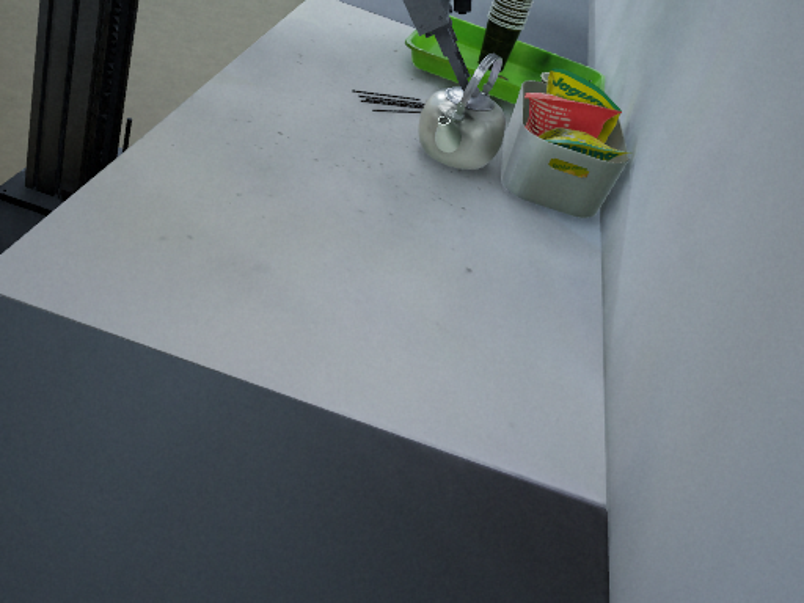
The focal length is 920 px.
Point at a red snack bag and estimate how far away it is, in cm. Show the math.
Location: (569, 112)
Edges: (529, 114), (612, 116)
Size in the image = sqrt((612 - 529)**2 + (116 - 114)**2) = 83 px
Physical size ~ 12.0 cm
Depth = focal length * physical size / size in the image = 920 * 12.0 / 83 = 133.0 cm
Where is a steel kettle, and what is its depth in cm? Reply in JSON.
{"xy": [482, 137], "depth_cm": 130.2}
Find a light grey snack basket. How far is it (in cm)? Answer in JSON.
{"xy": [537, 184], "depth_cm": 129.1}
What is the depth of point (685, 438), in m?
0.696
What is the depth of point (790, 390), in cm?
55.1
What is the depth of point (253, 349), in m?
0.859
